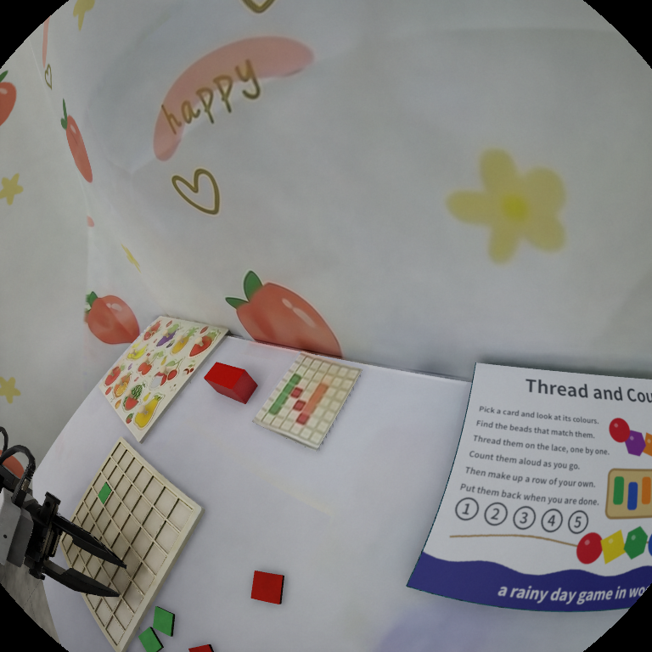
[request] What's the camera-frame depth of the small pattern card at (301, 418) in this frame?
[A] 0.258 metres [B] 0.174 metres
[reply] A
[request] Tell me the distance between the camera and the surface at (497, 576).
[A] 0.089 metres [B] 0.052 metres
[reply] A
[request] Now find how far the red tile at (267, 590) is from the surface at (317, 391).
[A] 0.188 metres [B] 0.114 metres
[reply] A
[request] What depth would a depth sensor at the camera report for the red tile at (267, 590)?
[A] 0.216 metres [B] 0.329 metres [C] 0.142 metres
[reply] C
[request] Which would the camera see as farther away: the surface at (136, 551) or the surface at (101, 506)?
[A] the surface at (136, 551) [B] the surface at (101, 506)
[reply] B
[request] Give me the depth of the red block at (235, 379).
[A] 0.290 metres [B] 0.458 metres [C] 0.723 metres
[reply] A
